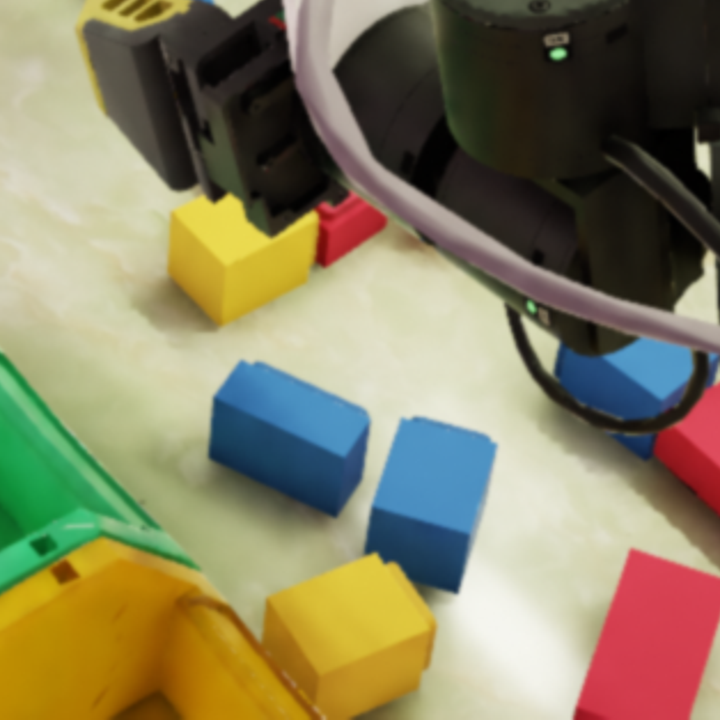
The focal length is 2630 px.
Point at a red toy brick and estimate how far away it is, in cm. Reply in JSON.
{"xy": [645, 656], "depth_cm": 78.6}
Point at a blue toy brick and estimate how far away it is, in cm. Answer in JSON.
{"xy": [423, 466], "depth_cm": 82.8}
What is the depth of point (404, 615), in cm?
78.8
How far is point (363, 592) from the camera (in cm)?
79.4
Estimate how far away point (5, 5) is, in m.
1.034
